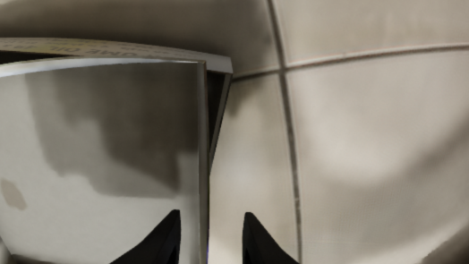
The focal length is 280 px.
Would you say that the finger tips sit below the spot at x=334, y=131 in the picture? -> Yes.
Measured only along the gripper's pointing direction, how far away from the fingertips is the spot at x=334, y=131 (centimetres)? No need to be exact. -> It's 5 cm.
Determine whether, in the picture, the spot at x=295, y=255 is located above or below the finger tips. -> The spot at x=295, y=255 appears below the finger tips in the picture.
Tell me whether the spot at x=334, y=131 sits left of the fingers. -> no
